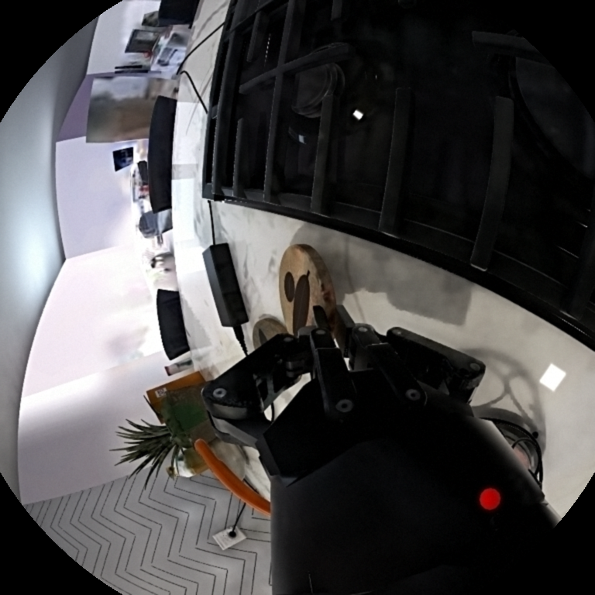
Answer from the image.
From where this photo was taken, how far away is the black stovetop at pixel (328, 179)?
1: 15.2 centimeters
2: 25.6 centimeters
1: 15.2 centimeters
Estimate the camera's range to the black power adapter at pixel (221, 275).
1: 33.3 centimeters
2: 54.5 centimeters
1: 33.3 centimeters
Taking 100 centimeters as the threshold, is the green plant at pixel (189, 421) beyond it from the camera?
1: Yes
2: No
2: No
camera distance: pixel (479, 299) less than pixel (404, 249)?
1: No
2: Yes
2: Yes
